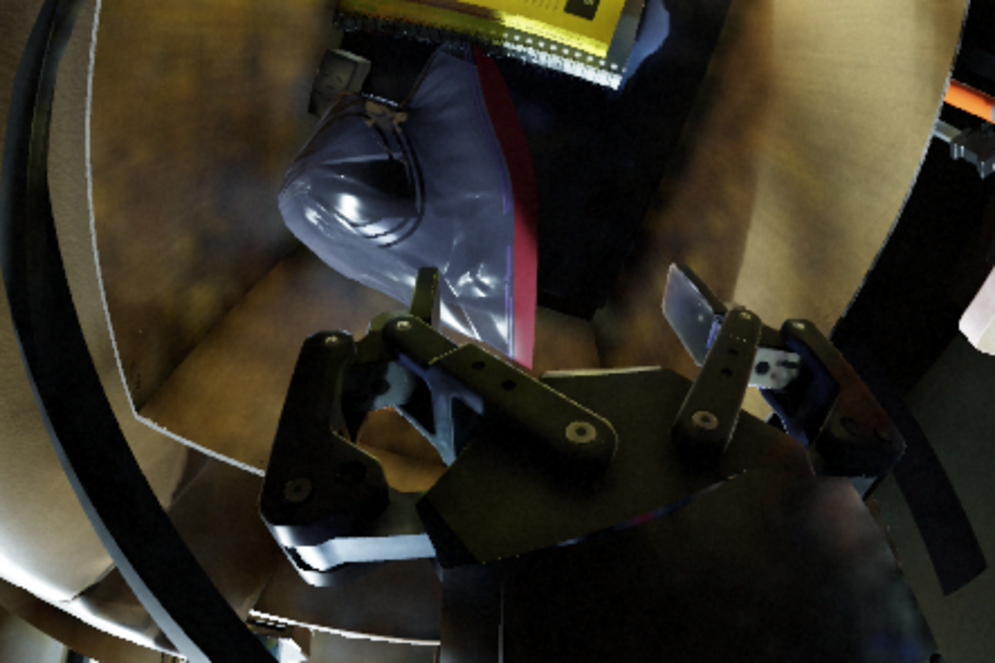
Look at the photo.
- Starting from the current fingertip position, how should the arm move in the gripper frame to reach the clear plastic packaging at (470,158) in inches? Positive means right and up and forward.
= (-1.2, 0.7, 5.6)
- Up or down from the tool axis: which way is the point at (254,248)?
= down
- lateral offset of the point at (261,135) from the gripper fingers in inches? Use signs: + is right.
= -6.9
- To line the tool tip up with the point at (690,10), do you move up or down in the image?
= up
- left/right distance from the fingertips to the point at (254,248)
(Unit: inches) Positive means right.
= -7.9
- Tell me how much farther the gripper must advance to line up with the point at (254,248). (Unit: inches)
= 5.5
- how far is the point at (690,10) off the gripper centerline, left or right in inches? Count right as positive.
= 5.0
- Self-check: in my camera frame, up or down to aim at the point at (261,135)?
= up
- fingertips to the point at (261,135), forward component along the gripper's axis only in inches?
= 5.2
